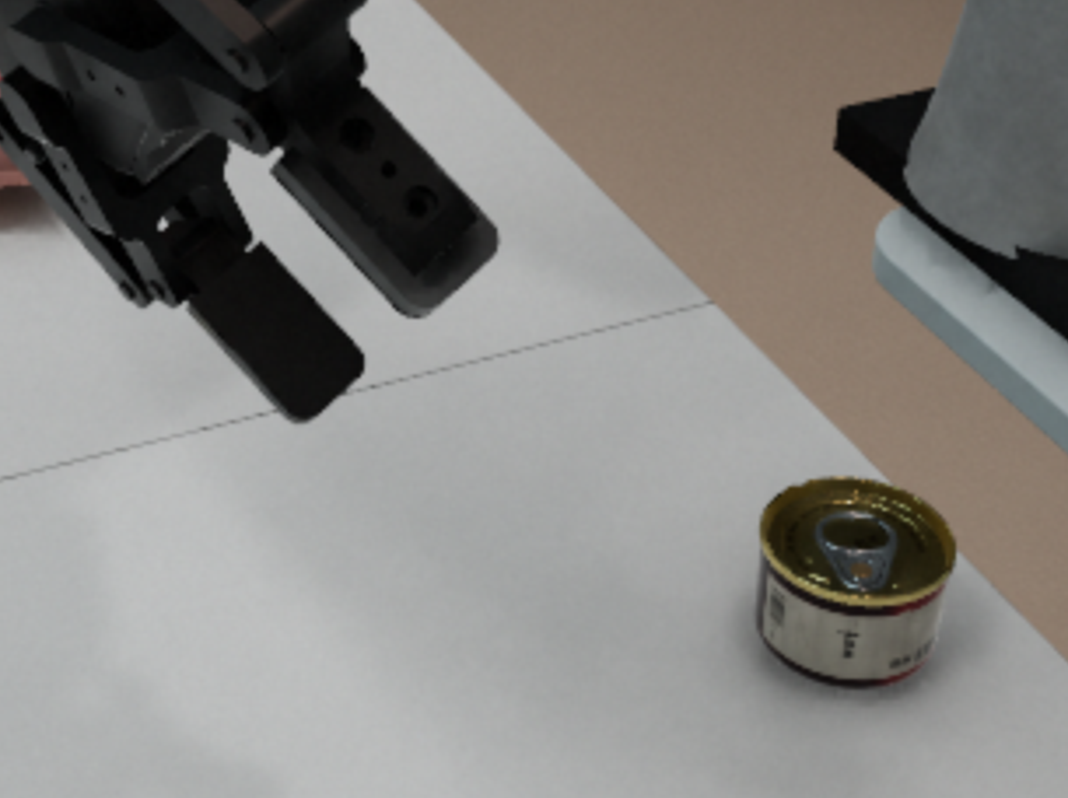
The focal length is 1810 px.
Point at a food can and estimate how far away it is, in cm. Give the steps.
Location: (842, 596)
Edges: (845, 689), (862, 479)
Apparent size = √((862 - 845)² + (689 - 479)²) = 211 px
Real size ≈ 6.2 cm
Depth = focal length × real size / apparent size = 1810 × 6.2 / 211 = 53.2 cm
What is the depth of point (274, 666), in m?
0.534
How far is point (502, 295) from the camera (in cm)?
69.0
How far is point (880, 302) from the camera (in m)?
2.009
